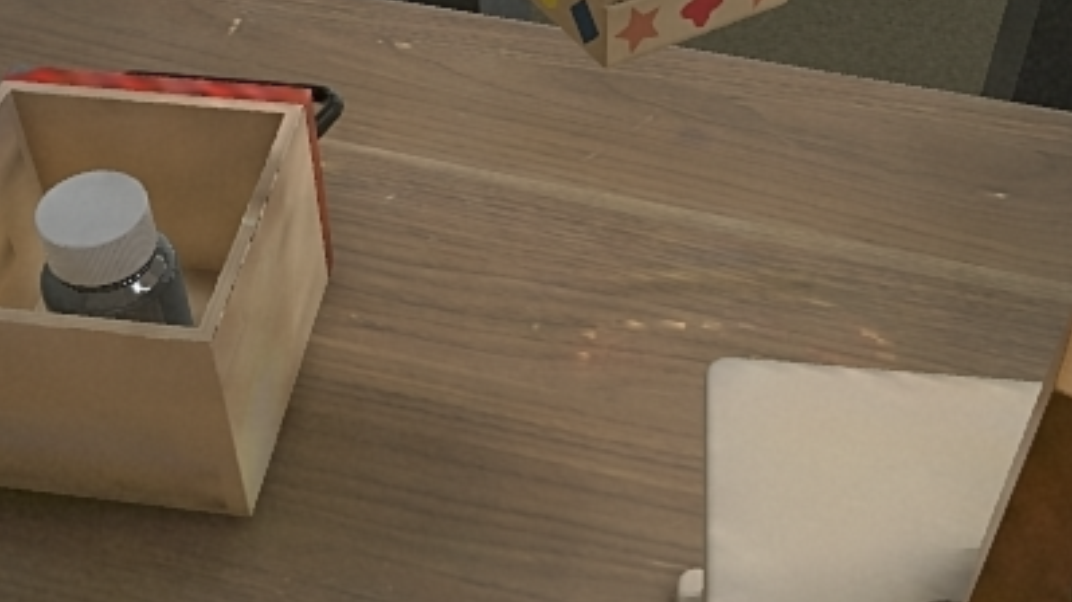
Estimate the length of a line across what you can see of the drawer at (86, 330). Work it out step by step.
Physical span ≈ 14.7 cm
Endpoints: (67, 494), (118, 72)
Span in the image = sqrt((118 - 67)^2 + (494 - 72)^2) = 425 px
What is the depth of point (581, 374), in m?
0.502
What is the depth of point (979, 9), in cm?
213.8
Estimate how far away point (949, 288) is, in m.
0.530
